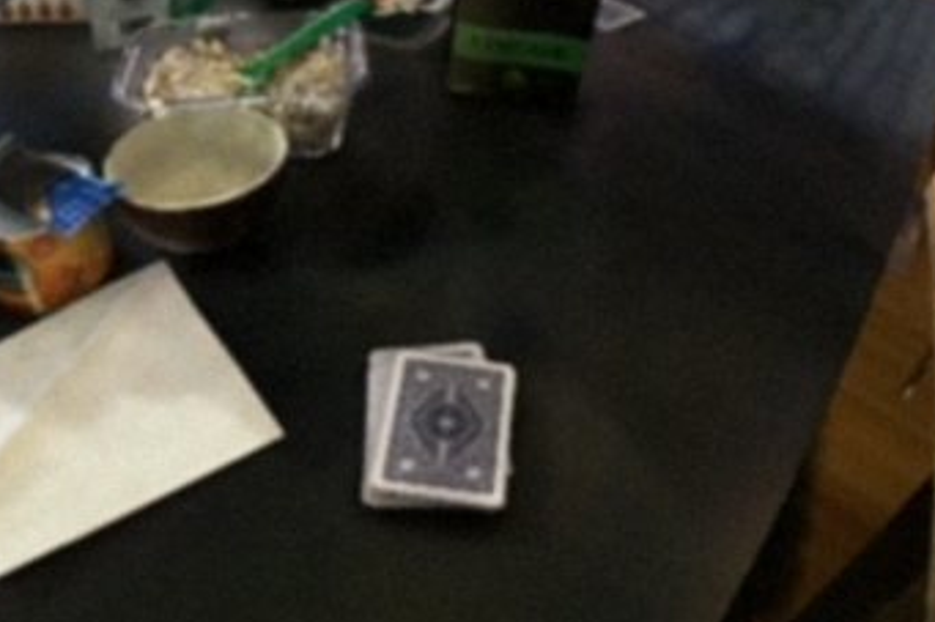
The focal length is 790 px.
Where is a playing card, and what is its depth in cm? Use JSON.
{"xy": [451, 415], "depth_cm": 40.0}
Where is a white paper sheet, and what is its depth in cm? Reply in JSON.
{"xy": [119, 382], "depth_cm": 40.7}
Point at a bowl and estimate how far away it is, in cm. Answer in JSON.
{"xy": [207, 209], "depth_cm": 41.2}
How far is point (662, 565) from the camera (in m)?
0.372
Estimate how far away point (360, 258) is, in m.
0.489
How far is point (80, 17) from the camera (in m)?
0.695
